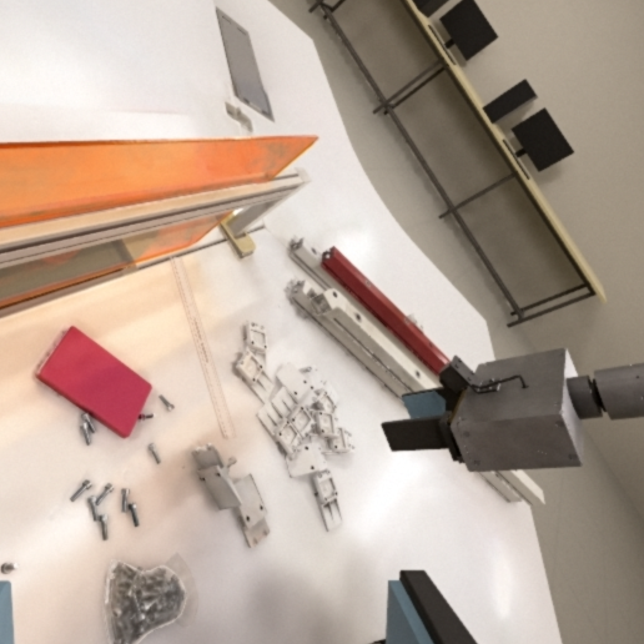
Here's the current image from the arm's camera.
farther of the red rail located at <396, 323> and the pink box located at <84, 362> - The red rail
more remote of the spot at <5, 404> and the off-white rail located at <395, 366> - The off-white rail located at <395, 366>
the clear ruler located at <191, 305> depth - 75.4 centimeters
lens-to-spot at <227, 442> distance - 70.6 centimeters
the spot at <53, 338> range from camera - 53.5 centimeters
